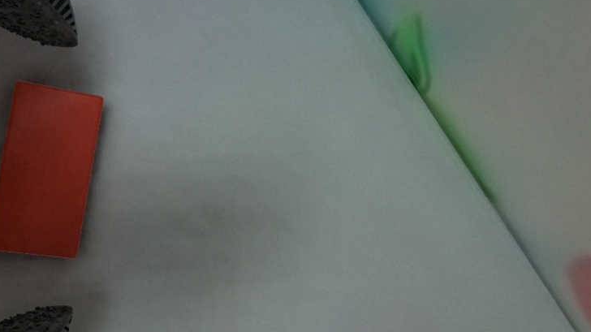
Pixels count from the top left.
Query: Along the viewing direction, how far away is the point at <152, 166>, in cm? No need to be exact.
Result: 24 centimeters.
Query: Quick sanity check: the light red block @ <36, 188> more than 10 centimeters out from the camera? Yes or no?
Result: Yes.
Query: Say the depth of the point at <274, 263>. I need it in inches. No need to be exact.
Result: 10 inches.
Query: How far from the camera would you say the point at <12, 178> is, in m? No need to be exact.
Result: 0.21 meters.
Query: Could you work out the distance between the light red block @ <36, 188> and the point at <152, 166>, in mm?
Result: 46 millimeters.
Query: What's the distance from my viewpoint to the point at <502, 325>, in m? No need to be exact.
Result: 0.30 meters.
